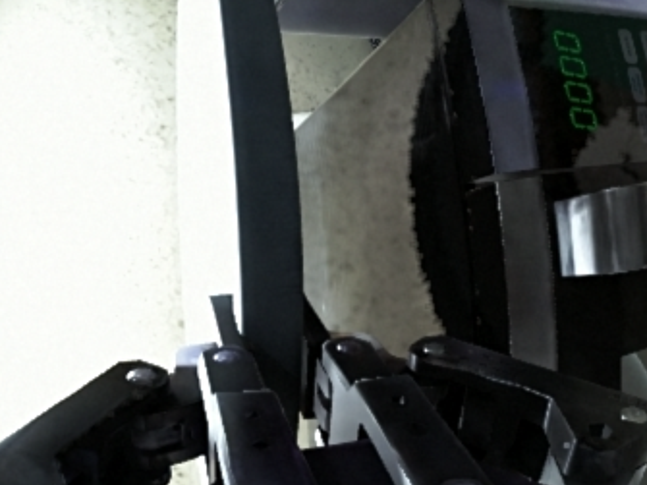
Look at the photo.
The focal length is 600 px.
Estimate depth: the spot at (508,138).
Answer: 23.4 cm.
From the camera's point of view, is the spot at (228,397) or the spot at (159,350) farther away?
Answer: The spot at (159,350).
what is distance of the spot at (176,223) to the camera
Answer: 56.4 cm.
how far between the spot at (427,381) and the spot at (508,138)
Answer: 13.5 cm.
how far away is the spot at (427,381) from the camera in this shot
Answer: 13.2 cm.
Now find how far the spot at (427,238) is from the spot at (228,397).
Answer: 20.1 cm.
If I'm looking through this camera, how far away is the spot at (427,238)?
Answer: 29.1 cm.
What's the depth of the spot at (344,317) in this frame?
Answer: 41.6 cm.
